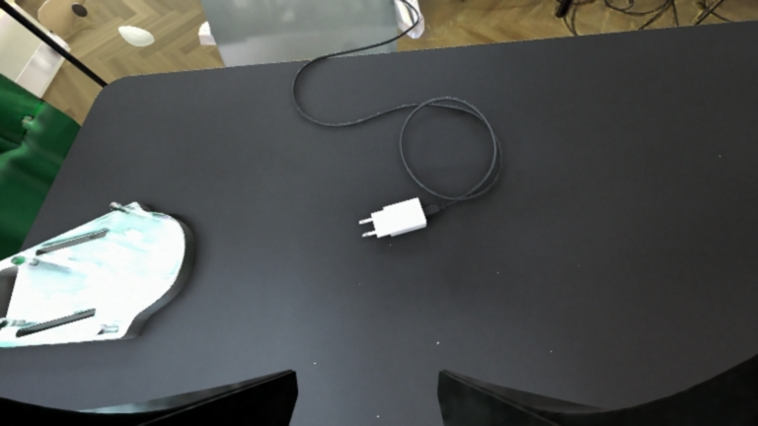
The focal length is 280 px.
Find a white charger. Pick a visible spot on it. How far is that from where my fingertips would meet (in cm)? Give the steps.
Where the fingertips would meet: pixel (367, 380), depth ≈ 10.3 cm
White charger: pixel (396, 225), depth ≈ 35.2 cm
Ahead = object depth - fingertip depth = 35.2 - 10.3 = 24.9 cm
Right of the fingertips ≈ 2.6 cm
Down from the fingertips ≈ -4.7 cm
Total distance = √(ahead² + right² + down²) = √(24.9² + 2.6² + (-4.7)²) = 25.5 cm
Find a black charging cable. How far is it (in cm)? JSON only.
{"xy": [427, 211], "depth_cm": 36.8}
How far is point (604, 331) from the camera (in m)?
0.306
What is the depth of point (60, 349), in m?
0.354
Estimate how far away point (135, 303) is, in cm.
34.6
